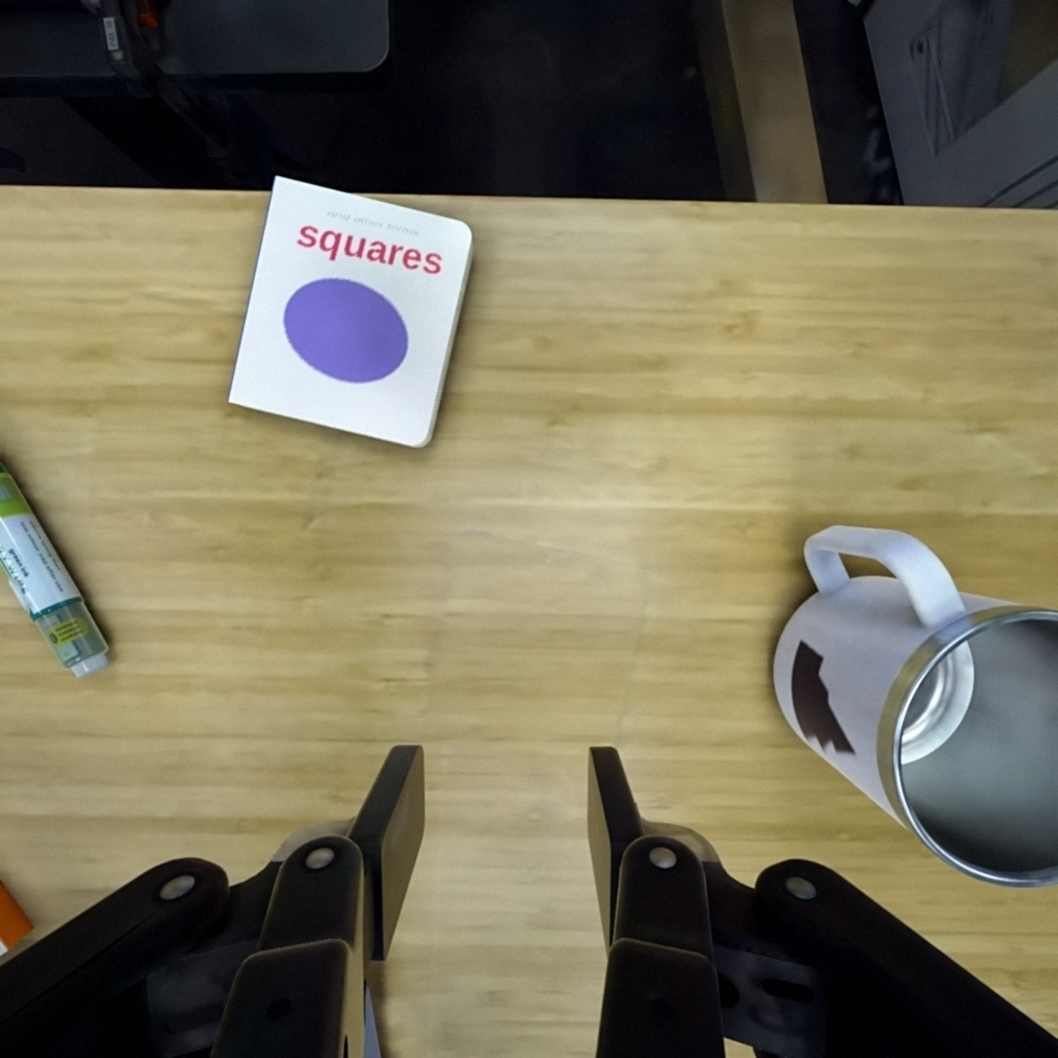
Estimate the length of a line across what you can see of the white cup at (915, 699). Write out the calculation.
True span ~ 9.4 cm
Edges: (915, 538), (915, 837)
Span in the image = 837 - 538 = 299 px
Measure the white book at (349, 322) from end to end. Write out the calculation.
True span ~ 10.0 cm
Edges: (326, 426), (377, 201)
Span in the image = sqrt((377 - 326)**2 + (426 - 201)**2) = 231 px
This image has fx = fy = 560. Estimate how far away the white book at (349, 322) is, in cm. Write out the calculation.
Depth = focal length * true span / span in the image = 560 * 10.0 / 231 = 24.2 cm
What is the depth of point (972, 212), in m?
0.255
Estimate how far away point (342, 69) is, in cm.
40.7
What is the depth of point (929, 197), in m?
1.046
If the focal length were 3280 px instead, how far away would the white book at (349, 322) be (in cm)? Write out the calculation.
Depth = focal length * true span / span in the image = 3280 * 10.0 / 231 = 142.0 cm
